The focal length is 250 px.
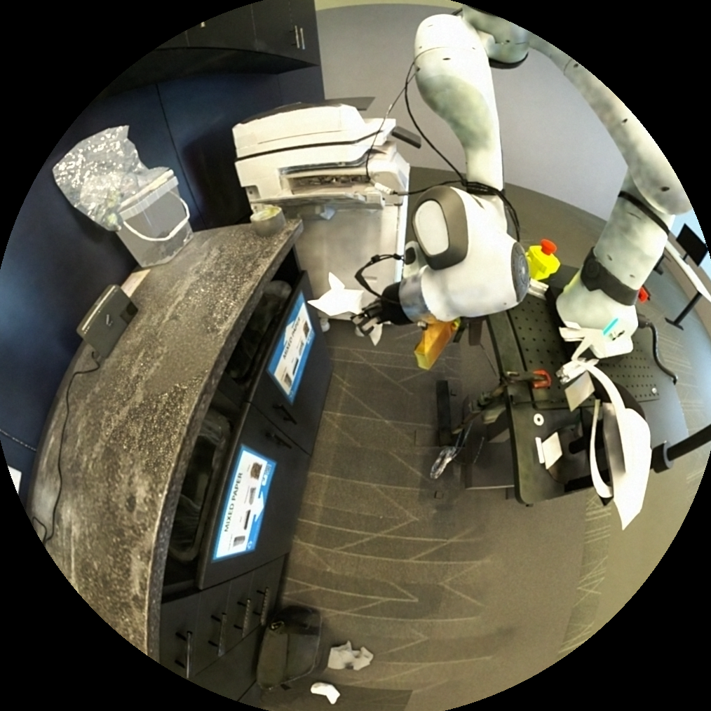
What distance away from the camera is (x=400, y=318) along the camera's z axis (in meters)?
0.39

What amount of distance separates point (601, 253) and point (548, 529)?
1257 mm

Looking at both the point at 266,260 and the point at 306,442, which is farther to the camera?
the point at 306,442

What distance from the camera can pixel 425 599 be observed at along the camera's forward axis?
0.69 meters

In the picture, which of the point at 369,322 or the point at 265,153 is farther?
the point at 265,153

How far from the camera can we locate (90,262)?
43.4 centimetres

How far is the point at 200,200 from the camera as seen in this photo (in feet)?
2.81

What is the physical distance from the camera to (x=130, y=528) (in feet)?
0.70

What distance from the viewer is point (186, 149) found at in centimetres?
65.2

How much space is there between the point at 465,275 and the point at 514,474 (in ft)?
0.97

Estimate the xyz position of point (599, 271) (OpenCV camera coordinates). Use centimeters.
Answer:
(39.1, -13.5, 25.3)

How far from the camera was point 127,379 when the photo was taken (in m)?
0.37

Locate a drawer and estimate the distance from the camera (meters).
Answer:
(219, 598), 0.336 meters

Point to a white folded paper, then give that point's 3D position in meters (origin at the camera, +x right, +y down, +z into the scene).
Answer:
(348, 302), at (-0.014, -0.108, 0.510)

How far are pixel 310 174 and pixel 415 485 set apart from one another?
1355 mm

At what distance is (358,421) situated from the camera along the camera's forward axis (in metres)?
1.19

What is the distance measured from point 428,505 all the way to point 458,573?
378 mm

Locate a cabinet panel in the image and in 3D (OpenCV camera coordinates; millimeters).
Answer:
[235,533], at (-285, 422, 447)

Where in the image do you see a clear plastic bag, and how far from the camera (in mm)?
(126, 186), 364 mm

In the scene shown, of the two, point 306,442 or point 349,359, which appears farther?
point 349,359

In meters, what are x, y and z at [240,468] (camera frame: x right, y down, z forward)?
(-0.259, 0.256, 0.491)
